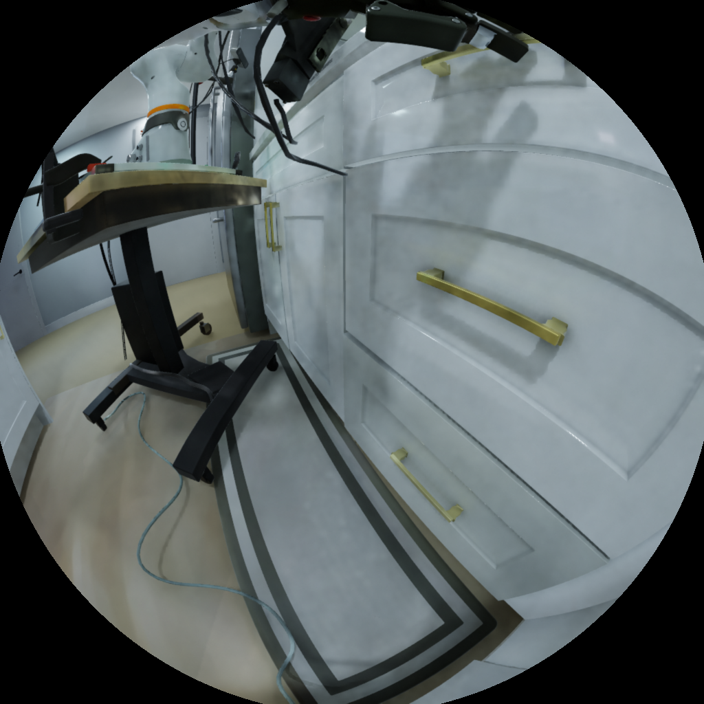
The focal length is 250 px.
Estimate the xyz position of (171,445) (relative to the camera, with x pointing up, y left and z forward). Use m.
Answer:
(-0.315, 0.606, 0.646)

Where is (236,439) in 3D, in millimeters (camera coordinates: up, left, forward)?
(-275, 361, 695)

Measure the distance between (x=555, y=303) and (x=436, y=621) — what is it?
0.60 metres

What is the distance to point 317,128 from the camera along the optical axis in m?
0.34

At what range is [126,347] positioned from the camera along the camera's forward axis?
117.8 cm

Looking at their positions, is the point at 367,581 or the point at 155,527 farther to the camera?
the point at 155,527

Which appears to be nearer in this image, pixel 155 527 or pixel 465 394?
pixel 465 394

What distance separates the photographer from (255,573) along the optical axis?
365mm

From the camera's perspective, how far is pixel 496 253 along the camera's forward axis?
0.575 feet

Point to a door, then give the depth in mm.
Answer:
(267, 261), 894 mm

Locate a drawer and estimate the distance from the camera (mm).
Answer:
[528,282], 158 mm

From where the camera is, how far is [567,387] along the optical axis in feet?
0.48

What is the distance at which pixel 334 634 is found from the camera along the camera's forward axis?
0.852ft

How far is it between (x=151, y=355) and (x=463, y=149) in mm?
1148

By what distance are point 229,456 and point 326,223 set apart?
66.9 centimetres

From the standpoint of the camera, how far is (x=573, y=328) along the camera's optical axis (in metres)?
0.13

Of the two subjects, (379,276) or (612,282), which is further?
(379,276)

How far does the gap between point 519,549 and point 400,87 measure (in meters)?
0.57

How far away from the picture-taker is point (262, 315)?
1.26 meters
